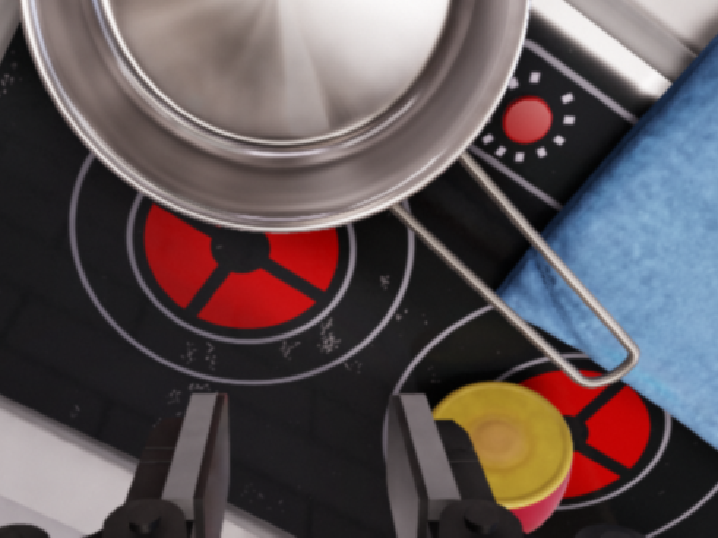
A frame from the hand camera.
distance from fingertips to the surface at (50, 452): 0.135 m
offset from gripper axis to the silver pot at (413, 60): 0.025 m right, 0.070 m up
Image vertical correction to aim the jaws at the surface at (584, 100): up
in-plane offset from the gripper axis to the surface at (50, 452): 0.082 m left, 0.058 m down
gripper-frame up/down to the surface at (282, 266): 0.013 m up
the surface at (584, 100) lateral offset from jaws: 0.067 m right
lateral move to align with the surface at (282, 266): 0.006 m left
